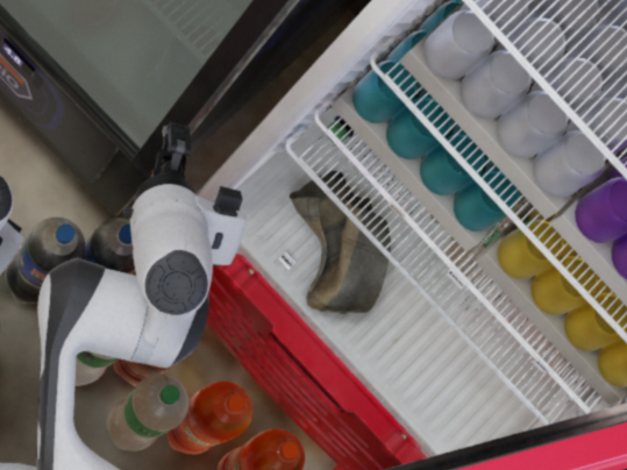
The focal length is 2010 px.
Can you estimate how far the green capped clear bottle located at (152,420) is from the white wire shelf located at (429,298)? Round it.

2 feet

How far does the green capped clear bottle located at (152,420) lie from the point of view of this shot? Round it.

10 feet

Could you tell me how far apart pixel (568,299) and pixel (342,220) really are? Round it.

2 feet

Which is closest to the camera between pixel (568,299) and pixel (342,220)?

pixel (568,299)

